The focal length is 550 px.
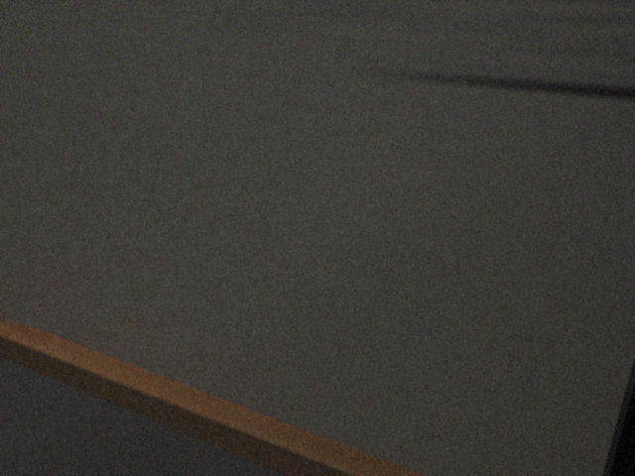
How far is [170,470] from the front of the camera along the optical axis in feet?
0.730

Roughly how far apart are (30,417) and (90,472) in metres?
0.040

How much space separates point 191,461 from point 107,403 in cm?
4.4

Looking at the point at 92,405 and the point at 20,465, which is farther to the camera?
the point at 20,465

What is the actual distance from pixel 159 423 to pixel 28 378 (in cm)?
7.6

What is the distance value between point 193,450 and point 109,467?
0.186 ft

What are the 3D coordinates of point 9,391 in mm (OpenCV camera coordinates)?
(-145, 72, 259)

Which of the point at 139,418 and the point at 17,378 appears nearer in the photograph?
the point at 139,418

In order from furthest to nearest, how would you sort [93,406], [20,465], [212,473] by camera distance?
[20,465] > [93,406] > [212,473]

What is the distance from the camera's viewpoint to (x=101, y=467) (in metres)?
0.245

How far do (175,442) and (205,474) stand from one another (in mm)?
17

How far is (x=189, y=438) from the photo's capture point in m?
0.211

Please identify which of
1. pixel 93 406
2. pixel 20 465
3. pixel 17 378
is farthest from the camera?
pixel 20 465

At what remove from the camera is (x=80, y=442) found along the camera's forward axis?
0.246 metres

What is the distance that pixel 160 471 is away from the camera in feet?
0.741

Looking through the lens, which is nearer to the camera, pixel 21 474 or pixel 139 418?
pixel 139 418

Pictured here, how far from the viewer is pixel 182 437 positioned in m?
0.212

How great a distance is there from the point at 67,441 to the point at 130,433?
0.045m

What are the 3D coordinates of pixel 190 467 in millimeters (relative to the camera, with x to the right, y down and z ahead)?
(-50, 90, 216)

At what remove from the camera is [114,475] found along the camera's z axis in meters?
0.242

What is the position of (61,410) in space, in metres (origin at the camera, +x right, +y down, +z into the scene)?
(-0.114, 0.076, 0.244)

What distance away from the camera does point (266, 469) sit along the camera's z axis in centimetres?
19.7

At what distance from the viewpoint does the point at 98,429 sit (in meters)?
0.236
